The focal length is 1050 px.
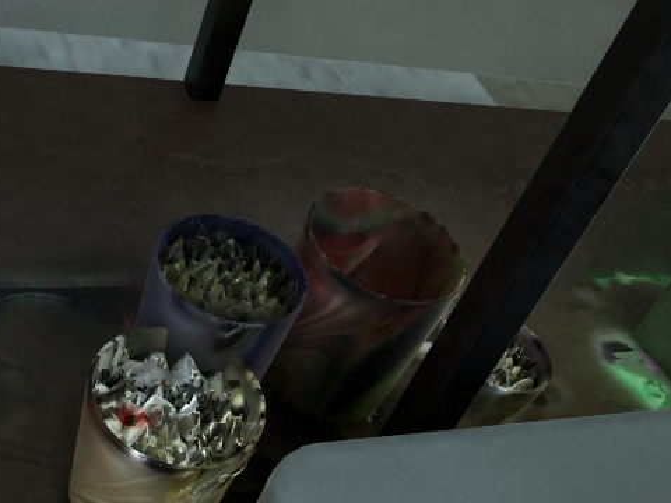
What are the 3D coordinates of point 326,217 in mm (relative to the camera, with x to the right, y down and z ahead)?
(-10, -37, 1120)

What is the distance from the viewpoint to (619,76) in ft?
2.582

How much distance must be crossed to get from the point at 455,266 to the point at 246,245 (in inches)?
8.86

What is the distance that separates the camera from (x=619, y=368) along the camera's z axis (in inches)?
54.90

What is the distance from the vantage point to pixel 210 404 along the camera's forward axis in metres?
0.915

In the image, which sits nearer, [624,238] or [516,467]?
[516,467]

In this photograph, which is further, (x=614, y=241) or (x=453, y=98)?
(x=453, y=98)

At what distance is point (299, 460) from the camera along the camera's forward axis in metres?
0.839

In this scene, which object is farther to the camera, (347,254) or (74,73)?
(74,73)

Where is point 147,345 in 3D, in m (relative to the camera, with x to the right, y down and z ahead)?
(-0.170, 0.086, 0.945)

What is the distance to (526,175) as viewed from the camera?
5.549ft

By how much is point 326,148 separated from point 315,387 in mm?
532

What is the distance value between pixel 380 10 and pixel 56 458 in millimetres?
1188

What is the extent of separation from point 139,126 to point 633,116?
2.611 feet

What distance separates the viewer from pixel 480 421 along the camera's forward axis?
114.1 cm

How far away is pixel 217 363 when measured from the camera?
950 mm

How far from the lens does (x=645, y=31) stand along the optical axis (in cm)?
76.6
